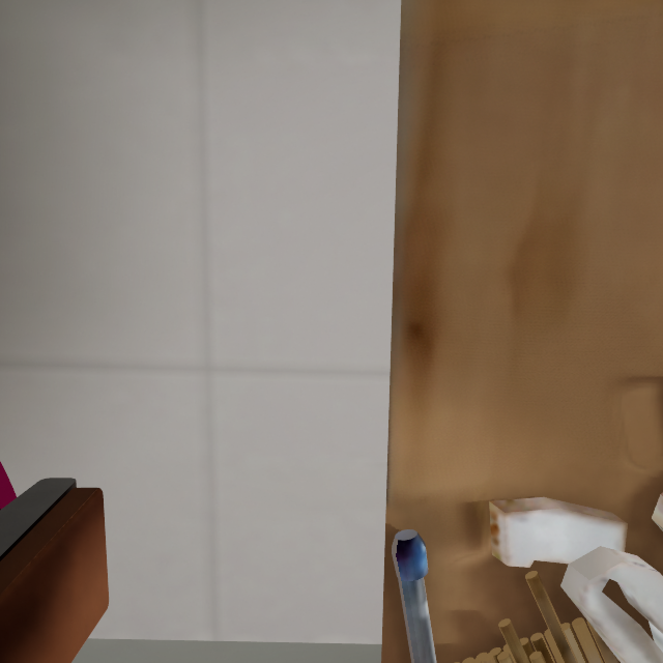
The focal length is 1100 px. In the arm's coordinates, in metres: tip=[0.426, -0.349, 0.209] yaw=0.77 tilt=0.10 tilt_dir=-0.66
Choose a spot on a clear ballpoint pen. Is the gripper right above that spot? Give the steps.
Clear ballpoint pen: at (415, 625)
Spot straight below the gripper: (412, 220)
Offset right in the image: about 0.002 m
Offset up in the image: about -0.124 m
Image right, in the arm's axes = (cos(yaw), sin(yaw)) = (cos(0.77), sin(0.77)) = (0.718, 0.696)
Image up, in the arm's axes = (-sin(yaw), cos(yaw)) = (-0.696, 0.718)
Move = offset right * image right + offset up * image up = 0.002 * (0.718, 0.696) + (-0.124) * (-0.696, 0.718) = (0.088, -0.088) m
Goal = tip + move = (0.426, -0.349) + (0.088, -0.088) = (0.514, -0.437) m
Length of the move = sqrt(0.088^2 + (-0.088)^2) = 0.124 m
Lined up (within 0.02 m)? 0.124 >= 0.02, so no
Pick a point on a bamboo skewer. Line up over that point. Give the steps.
Bamboo skewer: at (546, 610)
Spot straight below the gripper: (412, 220)
Offset right in the image: about 0.041 m
Offset up in the image: about -0.121 m
Image right, in the arm's axes = (cos(yaw), sin(yaw)) = (cos(0.77), sin(0.77)) = (0.718, 0.696)
Image up, in the arm's axes = (-sin(yaw), cos(yaw)) = (-0.696, 0.718)
Move = offset right * image right + offset up * image up = 0.041 * (0.718, 0.696) + (-0.121) * (-0.696, 0.718) = (0.114, -0.058) m
Goal = tip + move = (0.426, -0.349) + (0.114, -0.058) = (0.540, -0.407) m
Length of the move = sqrt(0.114^2 + (-0.058)^2) = 0.128 m
Lined up to begin with (within 0.02 m)? 0.128 >= 0.02, so no
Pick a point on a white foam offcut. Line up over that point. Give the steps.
White foam offcut: at (540, 530)
Spot straight below the gripper: (412, 220)
Offset right in the image: about 0.039 m
Offset up in the image: about -0.095 m
Image right, in the arm's axes = (cos(yaw), sin(yaw)) = (cos(0.77), sin(0.77)) = (0.718, 0.696)
Image up, in the arm's axes = (-sin(yaw), cos(yaw)) = (-0.696, 0.718)
Move = offset right * image right + offset up * image up = 0.039 * (0.718, 0.696) + (-0.095) * (-0.696, 0.718) = (0.094, -0.041) m
Goal = tip + move = (0.426, -0.349) + (0.094, -0.041) = (0.520, -0.390) m
Length of the move = sqrt(0.094^2 + (-0.041)^2) = 0.103 m
Lined up to begin with (within 0.02 m)? 0.103 >= 0.02, so no
